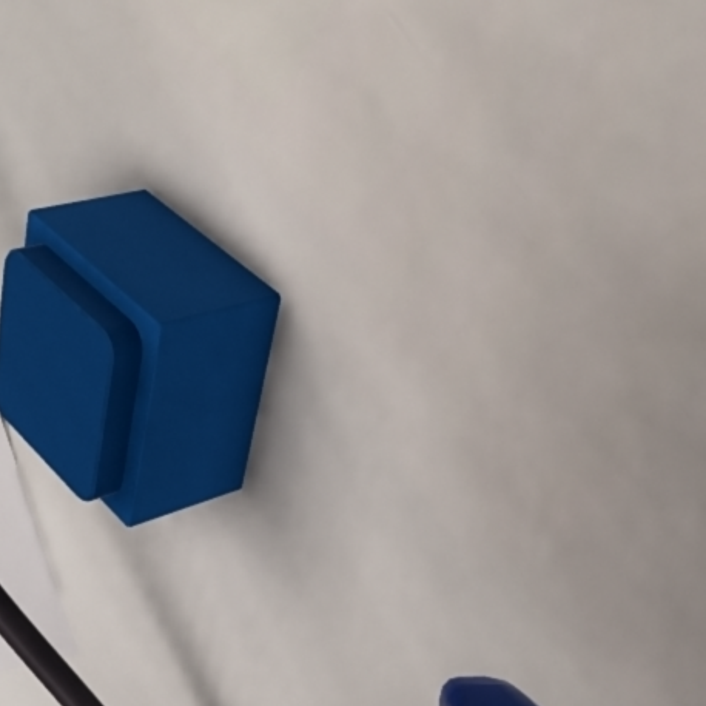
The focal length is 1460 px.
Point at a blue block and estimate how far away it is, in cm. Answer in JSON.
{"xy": [94, 307], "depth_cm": 18.3}
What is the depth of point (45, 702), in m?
0.266
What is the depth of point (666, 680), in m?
0.150
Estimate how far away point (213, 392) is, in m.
0.189
